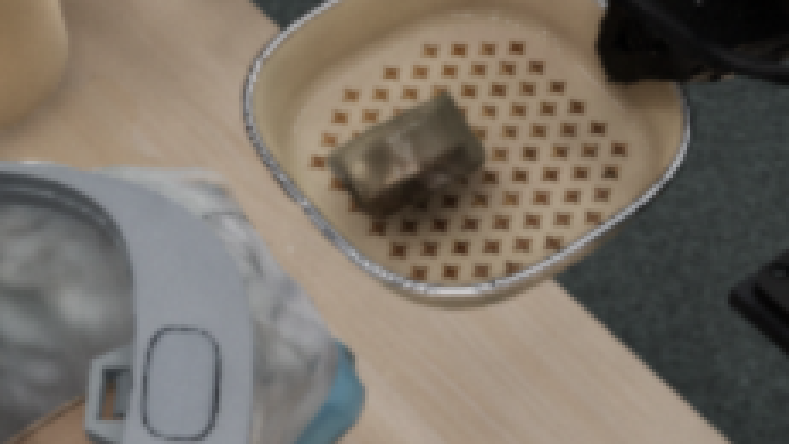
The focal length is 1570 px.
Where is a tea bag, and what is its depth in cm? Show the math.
Position in the image: (438, 151)
Opposite edges: (345, 190), (470, 127)
Size in pixels = √((470 − 345)² + (190 − 127)²) = 140 px
Actual size ≈ 5.0 cm
Distance = focal length × actual size / size in pixels = 1570 × 5.0 / 140 = 56.1 cm
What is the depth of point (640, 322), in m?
1.638
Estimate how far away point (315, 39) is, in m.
0.588
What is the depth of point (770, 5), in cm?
50.1
